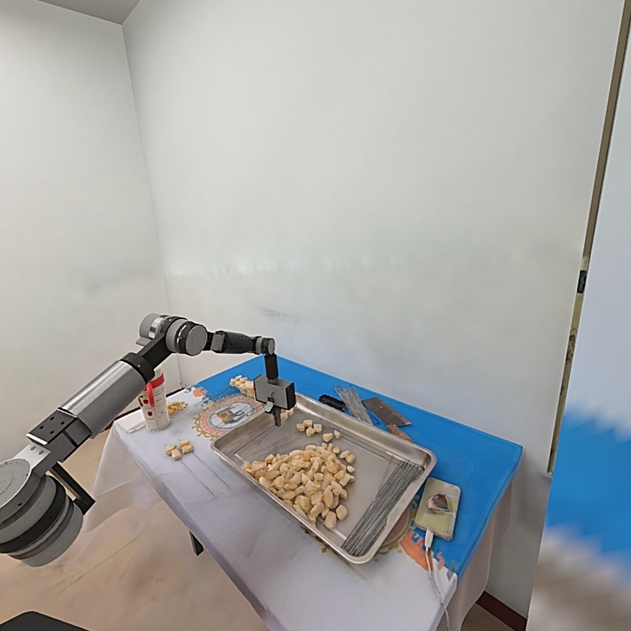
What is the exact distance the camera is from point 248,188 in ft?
5.18

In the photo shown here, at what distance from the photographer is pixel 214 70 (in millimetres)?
1514

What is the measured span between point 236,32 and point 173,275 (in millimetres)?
1589

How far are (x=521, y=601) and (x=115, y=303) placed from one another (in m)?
2.71

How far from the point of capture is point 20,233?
6.077ft

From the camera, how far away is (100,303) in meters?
2.27

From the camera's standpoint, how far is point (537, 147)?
82.7 centimetres

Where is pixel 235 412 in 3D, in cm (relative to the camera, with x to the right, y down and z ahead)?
(-32.4, 38.6, 129.5)

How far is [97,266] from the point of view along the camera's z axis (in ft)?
7.19

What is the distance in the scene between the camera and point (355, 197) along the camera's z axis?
1.20m

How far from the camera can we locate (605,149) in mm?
736

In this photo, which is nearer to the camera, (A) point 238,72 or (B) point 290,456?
(B) point 290,456

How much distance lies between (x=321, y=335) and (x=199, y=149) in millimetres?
1238

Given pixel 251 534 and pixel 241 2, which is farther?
pixel 241 2

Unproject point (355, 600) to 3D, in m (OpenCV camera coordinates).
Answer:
(0.077, 0.565, 0.669)

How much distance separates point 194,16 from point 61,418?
1.87 metres

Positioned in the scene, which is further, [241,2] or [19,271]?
[19,271]

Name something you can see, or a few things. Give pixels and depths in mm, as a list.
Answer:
- cleaver [387,411]: 1244 mm
- steel tray [241,446]: 1100 mm
- pale green phone [433,510]: 832 mm
